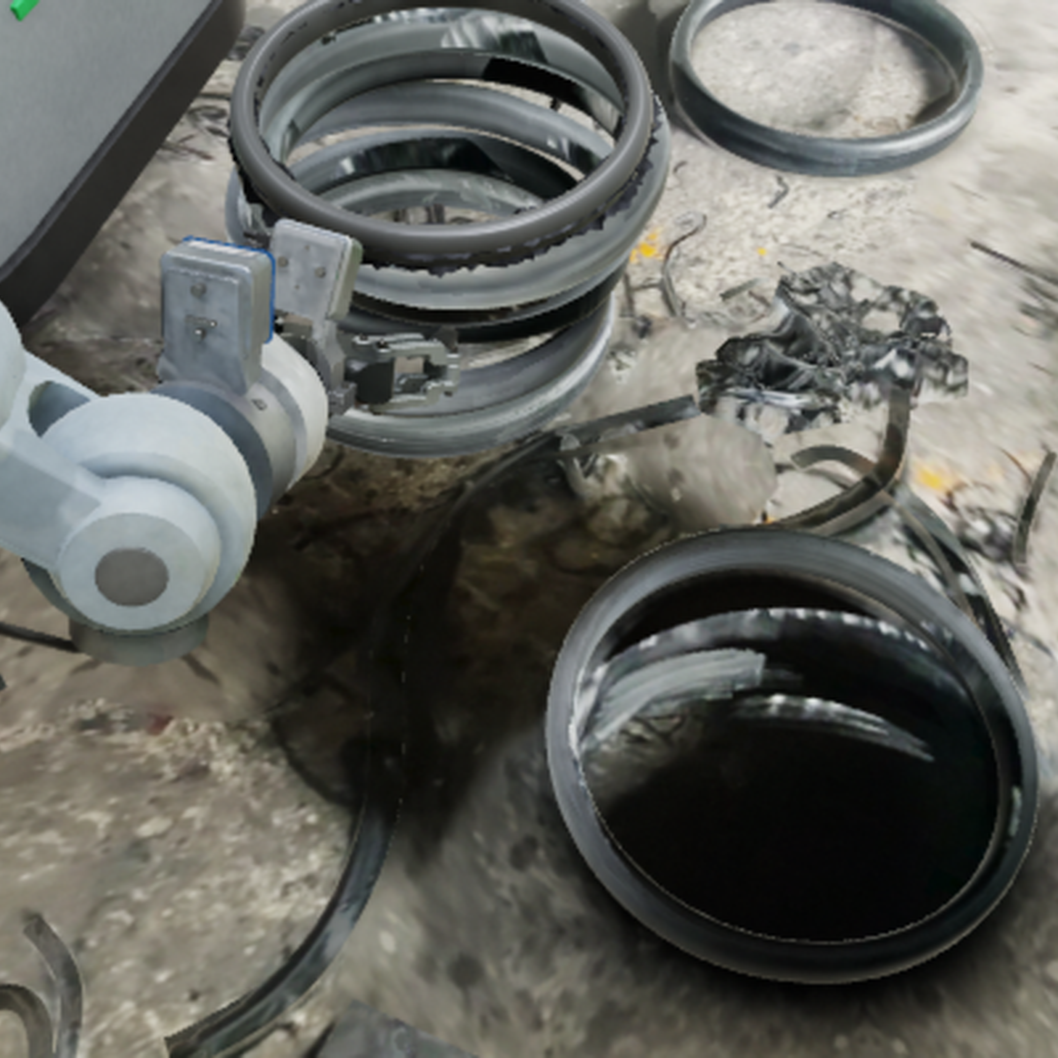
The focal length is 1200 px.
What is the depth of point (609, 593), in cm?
68.9
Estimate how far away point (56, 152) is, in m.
0.77
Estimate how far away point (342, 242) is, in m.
0.59
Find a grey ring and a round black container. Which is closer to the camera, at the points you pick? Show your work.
Grey ring: at (318, 165), depth ≈ 86.7 cm
Round black container: at (665, 569), depth ≈ 70.8 cm
Comparison: 70.8 < 86.7
Closer to the camera: round black container
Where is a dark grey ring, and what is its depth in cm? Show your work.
Position in the image: (477, 247)
Opposite edges: (227, 138), (655, 138)
Size in the image = 655 - 227 = 428 px
Actual size ≈ 24.4 cm
Distance = focal length · actual size / size in the image = 1200 · 24.4 / 428 = 68.4 cm
